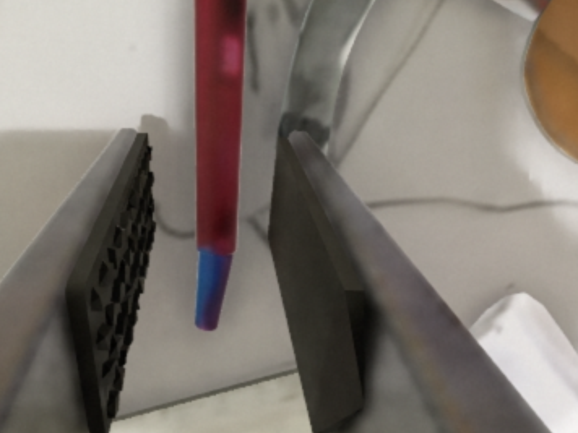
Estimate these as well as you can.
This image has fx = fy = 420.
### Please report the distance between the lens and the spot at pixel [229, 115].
Depth: 92 mm.

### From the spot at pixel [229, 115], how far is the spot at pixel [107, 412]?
Approximately 64 mm.

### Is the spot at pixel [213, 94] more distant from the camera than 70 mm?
Yes

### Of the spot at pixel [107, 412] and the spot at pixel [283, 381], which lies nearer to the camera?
Pretty sure it's the spot at pixel [107, 412].

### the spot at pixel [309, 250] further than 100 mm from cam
No

